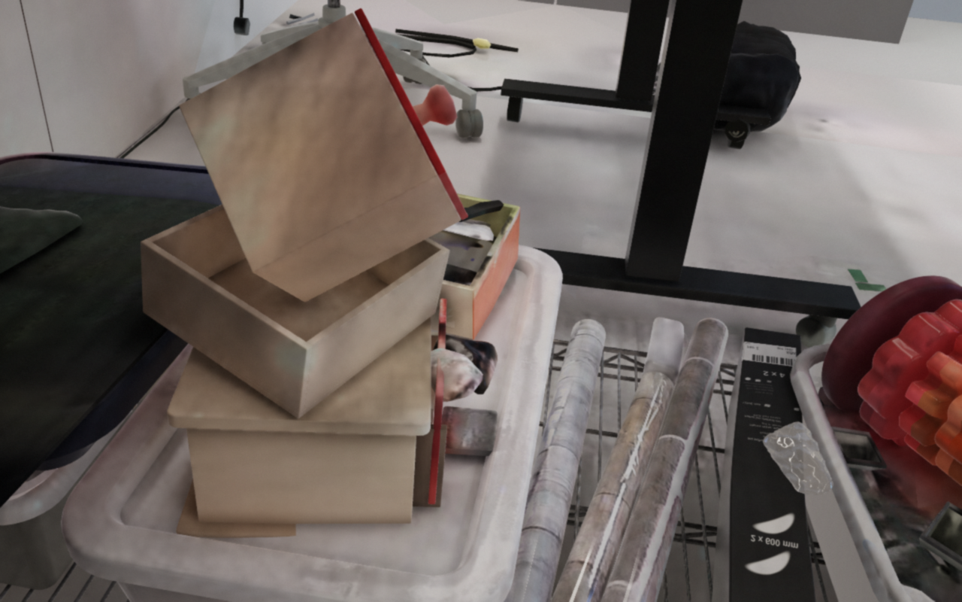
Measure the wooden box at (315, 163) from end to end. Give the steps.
Actual size ≈ 14.9 cm
Endpoints: (225, 211), (449, 94)
Size in pixels = sqrt((449 - 225)^2 + (211 - 94)^2) = 253 px
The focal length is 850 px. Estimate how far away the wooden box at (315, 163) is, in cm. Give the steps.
Depth = focal length * actual size / size in pixels = 850 * 14.9 / 253 = 50.1 cm
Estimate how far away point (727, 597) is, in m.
0.60
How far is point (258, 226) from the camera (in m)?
0.48
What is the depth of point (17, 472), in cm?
44.2
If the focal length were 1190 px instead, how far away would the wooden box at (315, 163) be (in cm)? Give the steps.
Depth = focal length * actual size / size in pixels = 1190 * 14.9 / 253 = 70.1 cm
